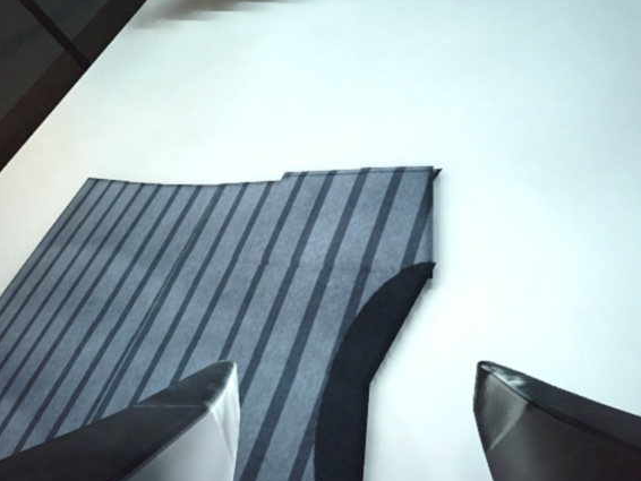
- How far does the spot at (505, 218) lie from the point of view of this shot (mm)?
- about 305 millimeters
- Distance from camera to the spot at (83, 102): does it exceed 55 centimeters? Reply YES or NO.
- YES
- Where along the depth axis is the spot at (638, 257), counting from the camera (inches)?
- about 10.2 inches
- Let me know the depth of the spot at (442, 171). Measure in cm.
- about 34.8 centimeters
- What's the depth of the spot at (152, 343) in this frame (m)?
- about 0.366 meters
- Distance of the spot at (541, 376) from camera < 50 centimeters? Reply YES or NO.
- YES
